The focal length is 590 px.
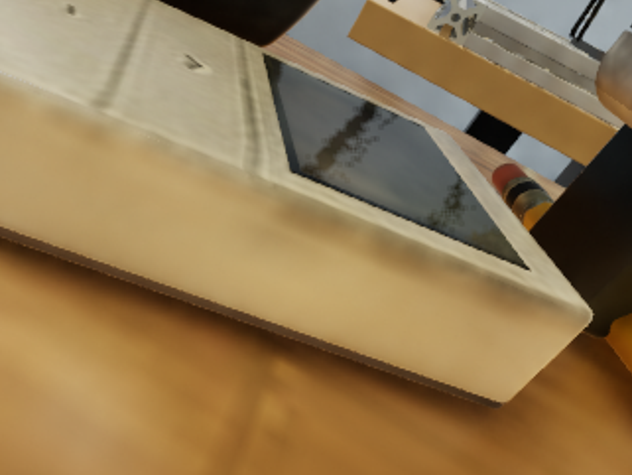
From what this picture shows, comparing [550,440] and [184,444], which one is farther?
[550,440]

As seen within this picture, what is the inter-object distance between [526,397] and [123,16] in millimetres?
65

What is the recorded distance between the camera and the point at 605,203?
0.10 meters

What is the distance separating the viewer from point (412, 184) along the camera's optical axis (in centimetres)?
6.8

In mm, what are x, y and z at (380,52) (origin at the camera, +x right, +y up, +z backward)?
(59, 181, -596)

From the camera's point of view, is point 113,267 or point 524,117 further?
point 524,117

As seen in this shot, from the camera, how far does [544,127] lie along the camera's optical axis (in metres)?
0.59

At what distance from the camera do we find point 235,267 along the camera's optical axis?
0.05 m

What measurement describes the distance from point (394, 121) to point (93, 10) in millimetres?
44

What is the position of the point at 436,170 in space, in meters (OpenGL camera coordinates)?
(0.014, 0.008, -0.077)

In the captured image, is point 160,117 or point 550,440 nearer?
point 160,117

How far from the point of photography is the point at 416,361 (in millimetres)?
63

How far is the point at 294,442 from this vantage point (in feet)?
0.17

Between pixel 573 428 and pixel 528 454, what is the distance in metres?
0.01

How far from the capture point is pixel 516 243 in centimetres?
6.9

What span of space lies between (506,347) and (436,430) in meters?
0.01

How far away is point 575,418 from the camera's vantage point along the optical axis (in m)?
0.08
